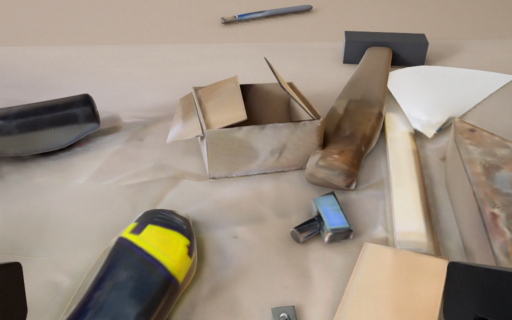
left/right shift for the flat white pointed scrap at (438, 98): right by 16.1cm
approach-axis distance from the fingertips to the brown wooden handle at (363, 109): 26.1cm
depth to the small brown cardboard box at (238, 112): 31.9cm
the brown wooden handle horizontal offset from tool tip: right by 8.8cm
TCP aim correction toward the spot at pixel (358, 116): right by 8.2cm and up by 0.5cm
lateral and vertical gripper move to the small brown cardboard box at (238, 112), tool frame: left by 0.7cm and up by 1.2cm
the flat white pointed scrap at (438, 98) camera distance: 40.4cm
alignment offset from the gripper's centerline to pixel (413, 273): right by 8.3cm and down by 5.4cm
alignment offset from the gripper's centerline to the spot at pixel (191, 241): left by 3.0cm and down by 4.7cm
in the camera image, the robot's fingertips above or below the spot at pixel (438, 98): below
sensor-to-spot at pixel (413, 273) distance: 23.3cm
